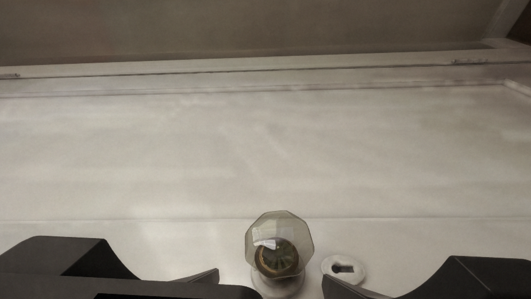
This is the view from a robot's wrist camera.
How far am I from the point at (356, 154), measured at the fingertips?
approx. 28 centimeters
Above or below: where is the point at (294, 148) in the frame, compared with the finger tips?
above
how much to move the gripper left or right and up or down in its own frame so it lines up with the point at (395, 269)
right 12 centimeters / down 4 centimeters
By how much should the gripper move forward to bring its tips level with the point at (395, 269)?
approx. 4 centimeters
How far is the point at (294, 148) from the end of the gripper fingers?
approx. 26 centimeters
